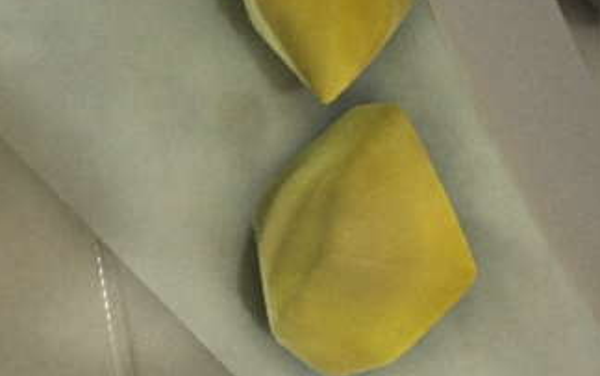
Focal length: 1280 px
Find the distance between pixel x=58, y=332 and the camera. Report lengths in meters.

Seen from the camera, pixel x=58, y=332 lies at a depth of 0.275 m.

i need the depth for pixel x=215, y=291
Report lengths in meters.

Pixel x=215, y=291 appears at a camera distance of 0.274 m.

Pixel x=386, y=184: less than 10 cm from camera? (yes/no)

no

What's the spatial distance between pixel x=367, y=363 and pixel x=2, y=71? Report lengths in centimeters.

Pixel x=367, y=363 and pixel x=2, y=71 are 9.8 cm apart.

